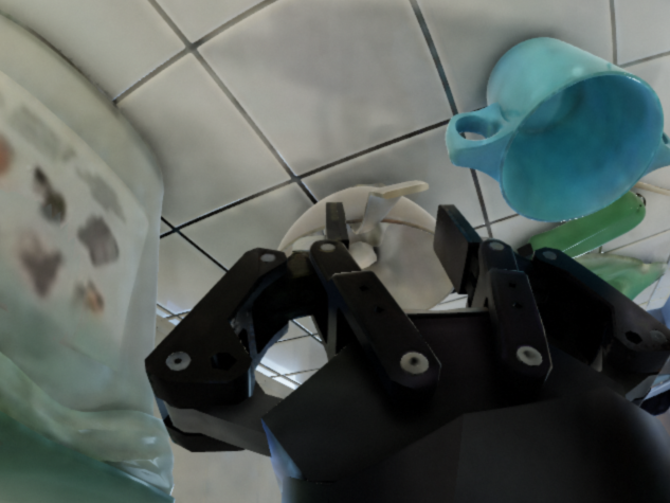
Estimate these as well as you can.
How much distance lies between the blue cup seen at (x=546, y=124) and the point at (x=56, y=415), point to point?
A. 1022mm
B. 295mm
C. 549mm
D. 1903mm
B. 295mm

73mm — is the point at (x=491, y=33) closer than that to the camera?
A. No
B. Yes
A. No

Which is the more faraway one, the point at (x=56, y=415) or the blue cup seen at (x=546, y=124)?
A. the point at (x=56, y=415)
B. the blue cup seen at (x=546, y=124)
B. the blue cup seen at (x=546, y=124)

